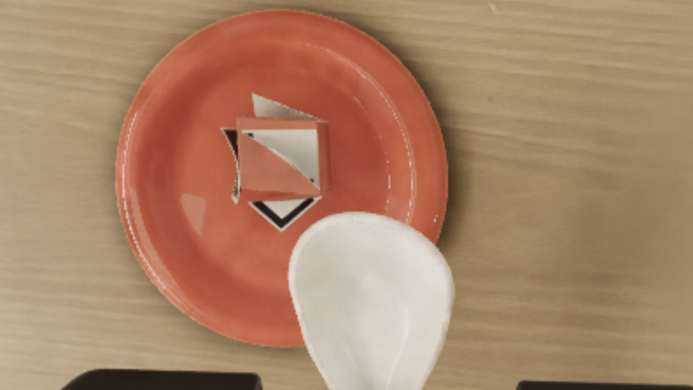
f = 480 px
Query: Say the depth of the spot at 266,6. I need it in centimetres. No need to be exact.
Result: 19
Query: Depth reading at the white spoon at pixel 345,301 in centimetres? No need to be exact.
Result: 14
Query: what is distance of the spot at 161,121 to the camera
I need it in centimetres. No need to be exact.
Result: 19
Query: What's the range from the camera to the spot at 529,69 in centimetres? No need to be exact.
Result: 18
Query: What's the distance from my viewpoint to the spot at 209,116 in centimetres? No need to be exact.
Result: 19
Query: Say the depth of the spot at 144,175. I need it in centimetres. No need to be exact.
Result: 19
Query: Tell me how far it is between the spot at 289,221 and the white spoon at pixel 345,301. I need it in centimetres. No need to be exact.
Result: 4
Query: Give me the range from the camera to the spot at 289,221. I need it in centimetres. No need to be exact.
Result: 17
